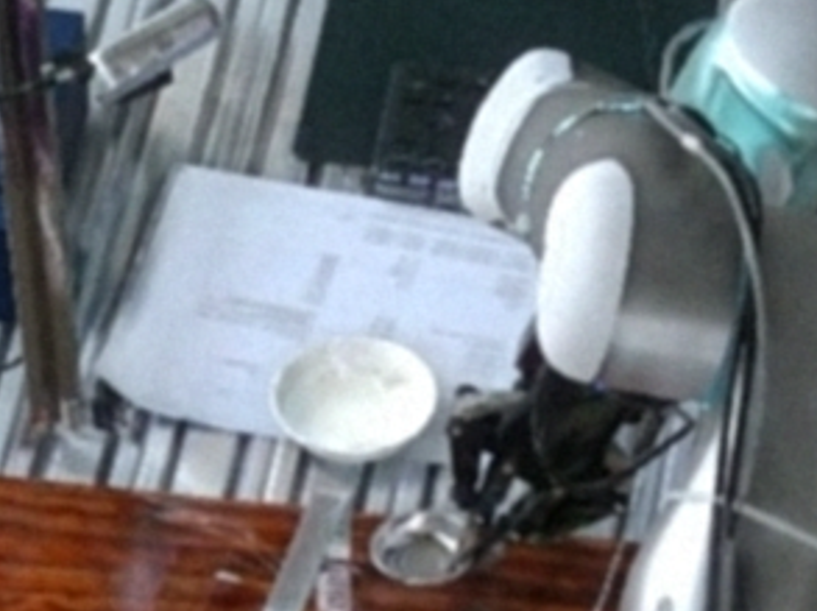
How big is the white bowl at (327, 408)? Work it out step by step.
True size ≈ 10.0 cm
Opposite edges: (271, 400), (434, 400)
Size in pixels = 434 - 271 = 163 px
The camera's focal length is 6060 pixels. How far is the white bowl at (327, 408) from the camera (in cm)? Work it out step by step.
Depth = focal length * true size / size in pixels = 6060 * 10.0 / 163 = 371.8 cm
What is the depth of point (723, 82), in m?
3.304
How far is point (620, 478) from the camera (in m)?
3.374
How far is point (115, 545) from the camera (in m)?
3.686
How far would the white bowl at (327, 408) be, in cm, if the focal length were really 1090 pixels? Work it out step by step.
Depth = focal length * true size / size in pixels = 1090 * 10.0 / 163 = 66.9 cm
